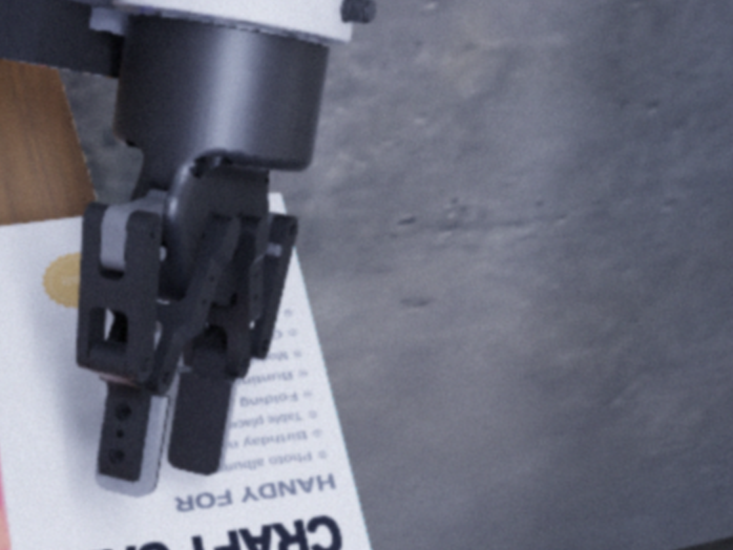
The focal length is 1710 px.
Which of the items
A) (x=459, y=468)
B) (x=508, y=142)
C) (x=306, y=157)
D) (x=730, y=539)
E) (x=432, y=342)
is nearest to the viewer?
(x=306, y=157)

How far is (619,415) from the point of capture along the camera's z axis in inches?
56.90

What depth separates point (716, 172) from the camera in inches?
46.88

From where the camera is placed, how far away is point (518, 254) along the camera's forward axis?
3.932 ft

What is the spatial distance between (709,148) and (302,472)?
1.760 ft

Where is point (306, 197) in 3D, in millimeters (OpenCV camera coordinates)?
(-38, -49, 1072)

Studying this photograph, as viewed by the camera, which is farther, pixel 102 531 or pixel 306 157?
pixel 102 531

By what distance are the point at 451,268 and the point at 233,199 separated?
22.34 inches

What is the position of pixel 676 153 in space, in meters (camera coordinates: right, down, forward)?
(0.209, -0.082, 1.157)

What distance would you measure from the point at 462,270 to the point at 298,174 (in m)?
0.188

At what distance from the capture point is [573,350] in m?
1.332

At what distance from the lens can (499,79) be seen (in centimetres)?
103.6

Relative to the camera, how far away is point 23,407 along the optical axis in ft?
2.399

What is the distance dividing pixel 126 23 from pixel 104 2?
25mm

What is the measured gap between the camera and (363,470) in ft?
4.551

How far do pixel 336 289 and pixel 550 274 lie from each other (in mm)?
167

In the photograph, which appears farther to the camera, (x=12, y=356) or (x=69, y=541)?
(x=12, y=356)

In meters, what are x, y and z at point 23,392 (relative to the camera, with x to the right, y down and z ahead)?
(-0.148, 0.051, 0.736)

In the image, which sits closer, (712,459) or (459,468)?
(459,468)

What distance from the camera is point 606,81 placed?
1.069 metres

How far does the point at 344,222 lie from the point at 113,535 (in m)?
0.439

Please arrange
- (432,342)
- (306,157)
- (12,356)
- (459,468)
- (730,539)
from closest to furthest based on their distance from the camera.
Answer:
1. (306,157)
2. (12,356)
3. (432,342)
4. (459,468)
5. (730,539)

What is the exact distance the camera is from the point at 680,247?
1.256 meters
